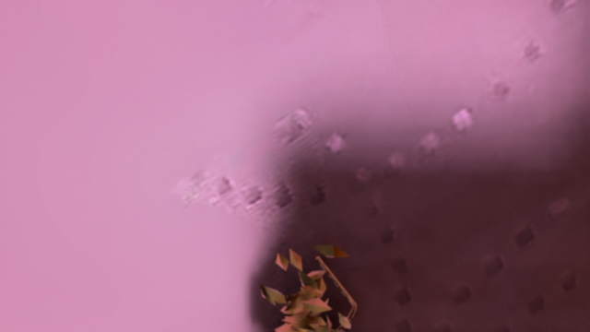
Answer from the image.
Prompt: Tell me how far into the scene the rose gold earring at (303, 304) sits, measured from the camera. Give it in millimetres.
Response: 120 mm

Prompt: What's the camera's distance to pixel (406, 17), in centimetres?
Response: 10.6 cm

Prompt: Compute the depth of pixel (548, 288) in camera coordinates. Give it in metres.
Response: 0.125 m

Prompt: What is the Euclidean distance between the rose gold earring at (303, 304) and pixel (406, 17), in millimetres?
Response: 64 mm

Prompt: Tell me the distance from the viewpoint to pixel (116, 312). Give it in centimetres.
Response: 13.3 cm

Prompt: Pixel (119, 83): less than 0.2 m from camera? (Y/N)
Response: Y

